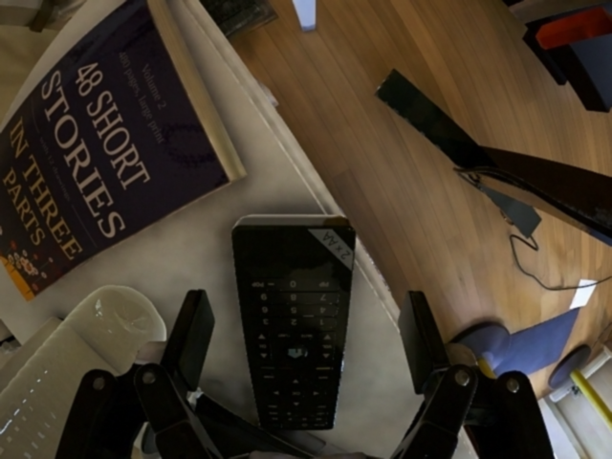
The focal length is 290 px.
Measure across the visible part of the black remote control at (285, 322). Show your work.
Actual size ≈ 5.4 cm
Endpoints: (240, 322), (347, 322)
Apparent size = 347 - 240 = 107 px
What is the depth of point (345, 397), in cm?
20.2
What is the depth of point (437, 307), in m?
0.929
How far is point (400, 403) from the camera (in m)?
0.208
